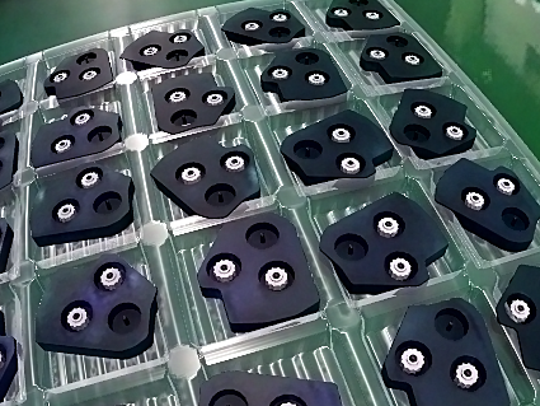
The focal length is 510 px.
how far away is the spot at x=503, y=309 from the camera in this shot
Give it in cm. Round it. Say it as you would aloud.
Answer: seventeen centimetres
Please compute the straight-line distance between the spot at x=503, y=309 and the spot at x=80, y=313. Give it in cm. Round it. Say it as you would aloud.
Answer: sixteen centimetres
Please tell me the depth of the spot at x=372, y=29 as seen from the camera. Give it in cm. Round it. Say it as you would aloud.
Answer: thirty centimetres
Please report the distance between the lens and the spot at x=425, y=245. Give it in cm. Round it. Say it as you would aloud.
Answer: nineteen centimetres
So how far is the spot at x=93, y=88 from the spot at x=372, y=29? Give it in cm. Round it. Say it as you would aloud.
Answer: seventeen centimetres
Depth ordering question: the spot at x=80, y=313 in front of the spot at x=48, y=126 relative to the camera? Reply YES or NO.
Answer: YES
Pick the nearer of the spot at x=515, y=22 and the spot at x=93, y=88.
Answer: the spot at x=93, y=88
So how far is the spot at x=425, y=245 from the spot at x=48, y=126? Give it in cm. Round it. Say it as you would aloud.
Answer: nineteen centimetres
